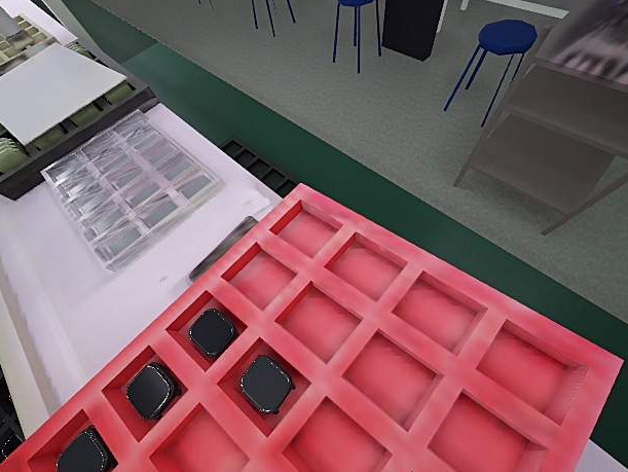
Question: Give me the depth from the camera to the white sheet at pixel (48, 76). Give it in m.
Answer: 0.581 m

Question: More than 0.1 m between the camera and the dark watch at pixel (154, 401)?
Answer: yes

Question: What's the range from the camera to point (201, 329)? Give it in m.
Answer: 0.246 m

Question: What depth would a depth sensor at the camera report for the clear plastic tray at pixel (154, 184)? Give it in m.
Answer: 0.460 m

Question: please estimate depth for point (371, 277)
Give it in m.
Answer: 0.260 m

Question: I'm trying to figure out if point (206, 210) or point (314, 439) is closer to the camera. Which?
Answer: point (314, 439)

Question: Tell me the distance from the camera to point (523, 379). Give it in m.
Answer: 0.194 m

